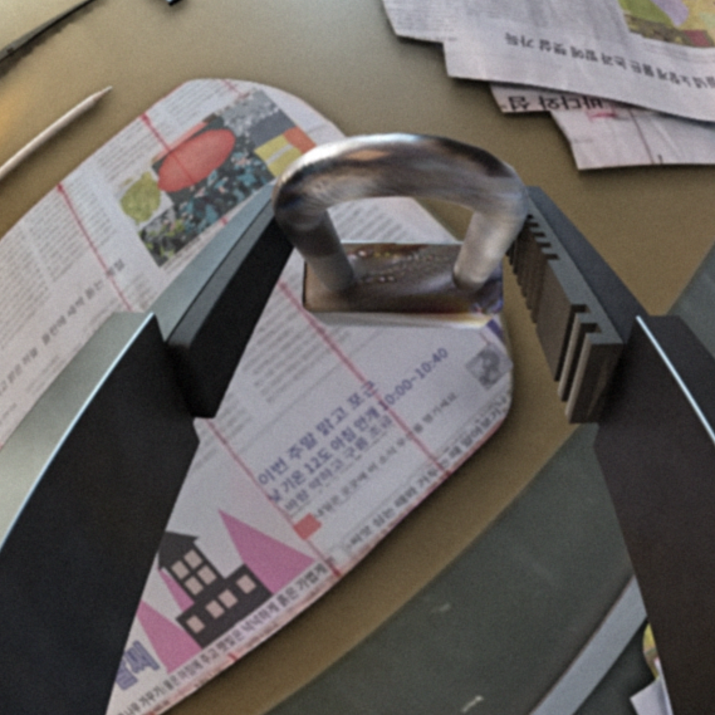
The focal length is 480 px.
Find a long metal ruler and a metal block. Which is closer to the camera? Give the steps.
Long metal ruler: pixel (603, 650), depth ≈ 20.5 cm
Metal block: pixel (372, 300), depth ≈ 12.5 cm
Comparison: 12.5 < 20.5
Closer to the camera: metal block
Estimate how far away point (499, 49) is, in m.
0.31
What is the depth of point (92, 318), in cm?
23.7
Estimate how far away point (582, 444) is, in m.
0.24
